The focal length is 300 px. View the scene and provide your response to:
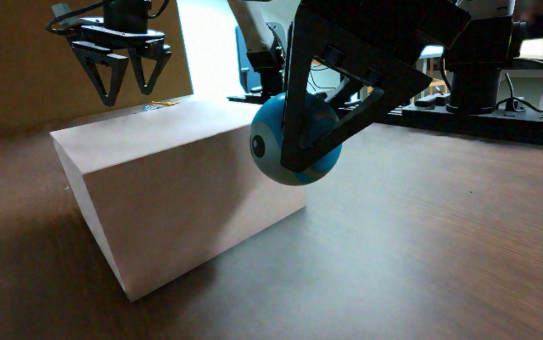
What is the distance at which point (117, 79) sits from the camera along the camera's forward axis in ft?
1.335

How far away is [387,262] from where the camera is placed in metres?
0.233

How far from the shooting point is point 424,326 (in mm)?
179

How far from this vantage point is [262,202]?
0.281 metres

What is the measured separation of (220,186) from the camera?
0.814 feet

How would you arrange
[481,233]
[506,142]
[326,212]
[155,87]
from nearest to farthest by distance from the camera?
[481,233] → [326,212] → [506,142] → [155,87]

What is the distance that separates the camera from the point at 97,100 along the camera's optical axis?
1.079 meters

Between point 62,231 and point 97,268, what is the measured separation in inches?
4.02

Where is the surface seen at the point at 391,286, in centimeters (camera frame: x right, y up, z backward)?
(8.3, -8.0, -21.0)

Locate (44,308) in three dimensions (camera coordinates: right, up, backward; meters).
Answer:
(-0.169, -0.103, -0.227)

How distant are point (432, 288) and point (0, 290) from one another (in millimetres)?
336

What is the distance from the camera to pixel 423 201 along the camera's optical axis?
0.306 metres

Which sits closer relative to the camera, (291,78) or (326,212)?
(291,78)

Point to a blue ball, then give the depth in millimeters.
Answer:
(265,121), 176 millimeters

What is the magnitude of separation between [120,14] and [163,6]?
0.056m

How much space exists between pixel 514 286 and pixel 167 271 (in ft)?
0.790

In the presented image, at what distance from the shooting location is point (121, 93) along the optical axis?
1.122 meters

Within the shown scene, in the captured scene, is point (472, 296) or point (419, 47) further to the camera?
point (472, 296)

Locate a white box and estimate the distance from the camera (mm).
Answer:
(200, 167), 233 mm
